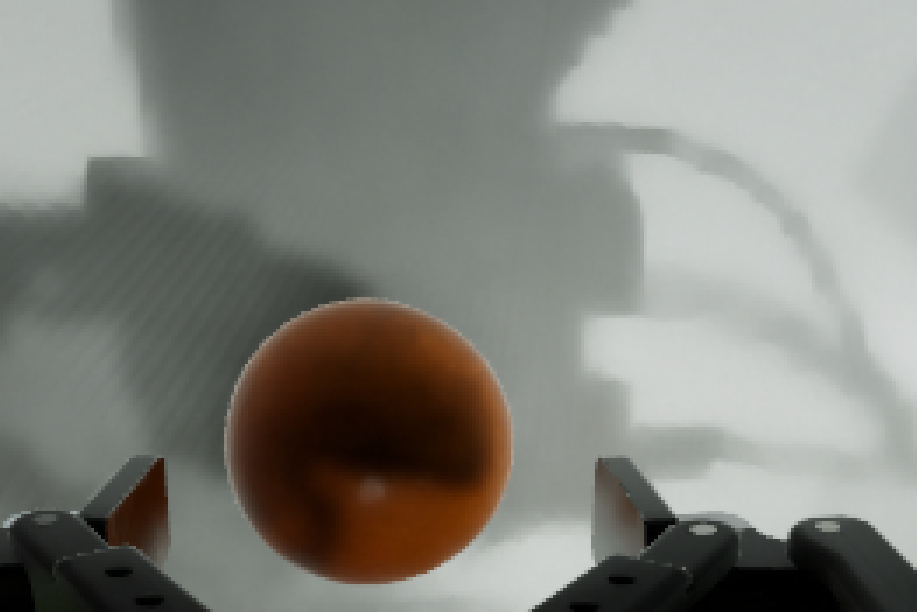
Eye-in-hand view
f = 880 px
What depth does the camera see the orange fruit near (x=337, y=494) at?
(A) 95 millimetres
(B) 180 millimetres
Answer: B
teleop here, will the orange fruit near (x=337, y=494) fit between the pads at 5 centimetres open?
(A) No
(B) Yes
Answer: A
